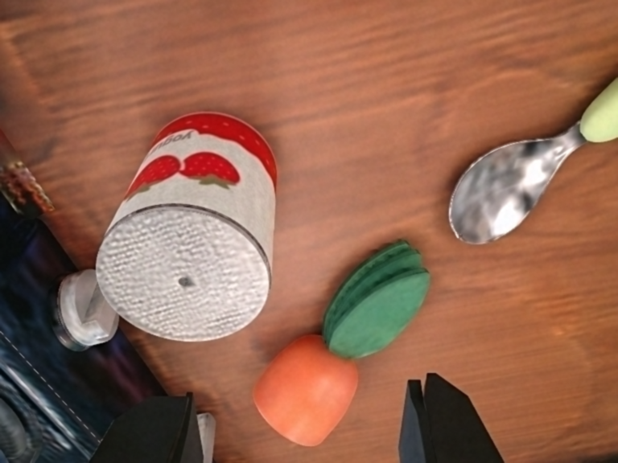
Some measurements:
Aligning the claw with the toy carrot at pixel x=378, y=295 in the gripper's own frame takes 2.8 centimeters to the right and 2.9 centimeters down.
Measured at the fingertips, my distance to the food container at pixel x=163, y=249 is 5.3 centimeters.
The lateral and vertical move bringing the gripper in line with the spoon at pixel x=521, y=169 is 7.6 centimeters to the right and 1.6 centimeters up.
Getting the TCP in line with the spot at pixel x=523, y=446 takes 11.7 centimeters to the right and 15.3 centimeters down.
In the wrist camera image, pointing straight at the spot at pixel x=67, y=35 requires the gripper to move up.
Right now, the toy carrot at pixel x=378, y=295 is 9.2 centimeters from the gripper tips.
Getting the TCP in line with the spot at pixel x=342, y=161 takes 1.3 centimeters to the right and 1.9 centimeters up.
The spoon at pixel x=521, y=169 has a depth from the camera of 18.9 centimeters.
